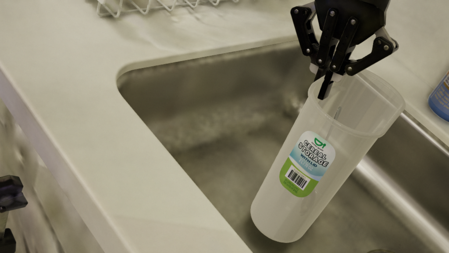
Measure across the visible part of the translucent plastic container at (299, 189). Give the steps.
Actual span ≈ 24.9 cm
Edge pixels: (254, 224), (376, 74)
Span in the image = √((376 − 254)² + (224 − 74)²) = 193 px
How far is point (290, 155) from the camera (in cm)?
61.6
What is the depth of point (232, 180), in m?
0.756
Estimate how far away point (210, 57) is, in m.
0.725
